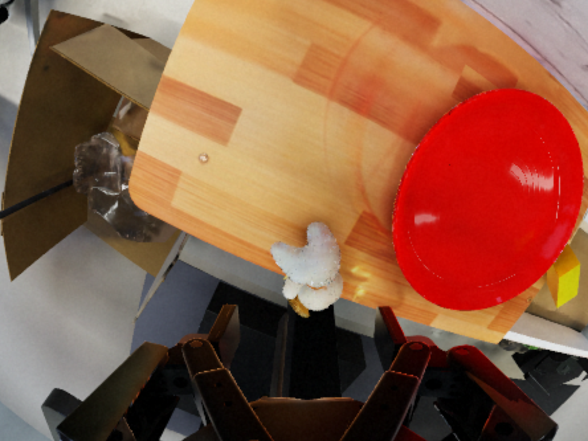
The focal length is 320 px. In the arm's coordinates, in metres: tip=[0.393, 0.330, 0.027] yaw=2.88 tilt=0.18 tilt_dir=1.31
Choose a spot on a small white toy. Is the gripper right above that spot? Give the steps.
Small white toy: at (321, 265)
Spot straight below the gripper: (307, 278)
Gap right in the image ≈ 0.008 m
Gap up in the image ≈ 0.007 m
Image right, in the arm's axes = (cos(yaw), sin(yaw)) = (cos(2.88), sin(2.88)) = (-0.966, 0.259)
Image up, in the arm's axes = (-sin(yaw), cos(yaw)) = (-0.259, -0.966)
Move = gap right × image right + gap up × image up = 0.008 × (-0.966, 0.259) + 0.007 × (-0.259, -0.966) = (-0.010, -0.005) m
New position = tip + move = (0.393, 0.330) + (-0.010, -0.005) = (0.383, 0.325) m
Distance to move = √((-0.010)² + (-0.005)²) = 0.011 m
Lined up (within 0.02 m)? 0.011 < 0.02, so yes
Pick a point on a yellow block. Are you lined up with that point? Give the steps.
Yellow block: at (564, 286)
Spot straight below the gripper: (307, 278)
Gap right in the image ≈ 0.232 m
Gap up in the image ≈ -0.035 m
Image right, in the arm's axes = (cos(yaw), sin(yaw)) = (cos(2.88), sin(2.88)) = (-0.966, 0.259)
Image up, in the arm's axes = (-sin(yaw), cos(yaw)) = (-0.259, -0.966)
Move = gap right × image right + gap up × image up = 0.232 × (-0.966, 0.259) + (-0.035) × (-0.259, -0.966) = (-0.215, 0.094) m
New position = tip + move = (0.393, 0.330) + (-0.215, 0.094) = (0.178, 0.424) m
Distance to move = √((-0.215)² + 0.094²) = 0.235 m
Lined up (within 0.02 m)? 0.235 ≥ 0.02, so no
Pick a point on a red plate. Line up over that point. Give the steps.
Red plate: at (456, 187)
Spot straight below the gripper: (307, 278)
Gap right in the image ≈ 0.109 m
Gap up in the image ≈ 0.049 m
Image right, in the arm's axes = (cos(yaw), sin(yaw)) = (cos(2.88), sin(2.88)) = (-0.966, 0.259)
Image up, in the arm's axes = (-sin(yaw), cos(yaw)) = (-0.259, -0.966)
Move = gap right × image right + gap up × image up = 0.109 × (-0.966, 0.259) + 0.049 × (-0.259, -0.966) = (-0.118, -0.019) m
New position = tip + move = (0.393, 0.330) + (-0.118, -0.019) = (0.275, 0.311) m
Distance to move = √((-0.118)² + (-0.019)²) = 0.120 m
Already lined up (within 0.02 m)? 0.120 ≥ 0.02, so no
